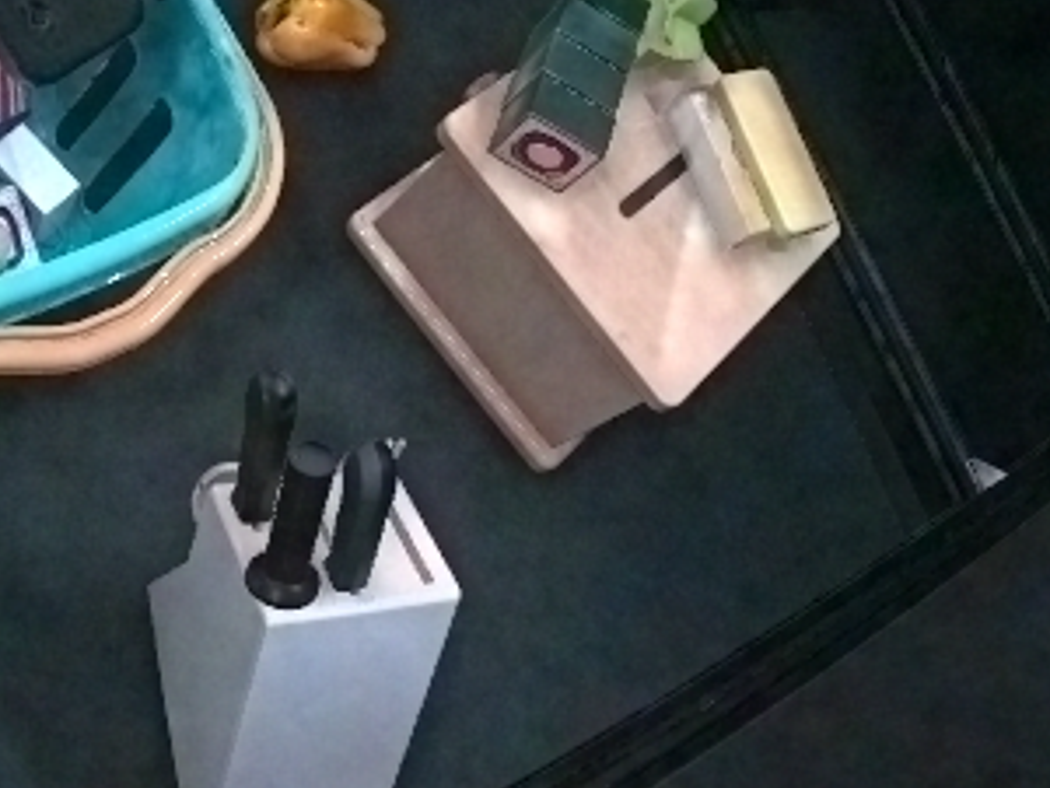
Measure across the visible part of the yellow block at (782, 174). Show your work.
Physical size ≈ 7.8 cm
Endpoints: (738, 73), (809, 234)
Size in the image = sqrt((809 - 738)^2 + (234 - 73)^2) = 176 px
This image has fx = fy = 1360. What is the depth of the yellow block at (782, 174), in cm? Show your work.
Distance from the camera = focal length * physical size / size in the image = 1360 * 7.8 / 176 = 60.3 cm
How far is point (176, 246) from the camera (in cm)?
46.0
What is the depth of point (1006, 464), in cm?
79.8
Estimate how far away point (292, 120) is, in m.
0.632
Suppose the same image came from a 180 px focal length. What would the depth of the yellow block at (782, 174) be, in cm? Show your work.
Distance from the camera = focal length * physical size / size in the image = 180 * 7.8 / 176 = 8.0 cm
